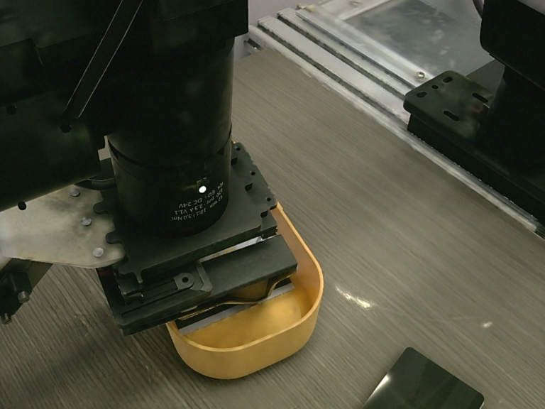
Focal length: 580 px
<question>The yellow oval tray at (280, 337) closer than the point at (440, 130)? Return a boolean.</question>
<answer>True</answer>
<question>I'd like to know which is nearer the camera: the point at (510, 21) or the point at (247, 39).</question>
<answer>The point at (510, 21).</answer>
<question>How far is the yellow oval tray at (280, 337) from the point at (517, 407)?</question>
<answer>15.2cm.</answer>
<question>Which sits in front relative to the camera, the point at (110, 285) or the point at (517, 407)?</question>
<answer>The point at (110, 285).</answer>
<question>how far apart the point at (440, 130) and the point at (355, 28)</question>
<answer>19.7cm.</answer>
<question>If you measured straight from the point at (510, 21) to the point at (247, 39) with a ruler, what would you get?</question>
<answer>34.4cm.</answer>
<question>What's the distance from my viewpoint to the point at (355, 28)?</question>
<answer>63.3cm.</answer>
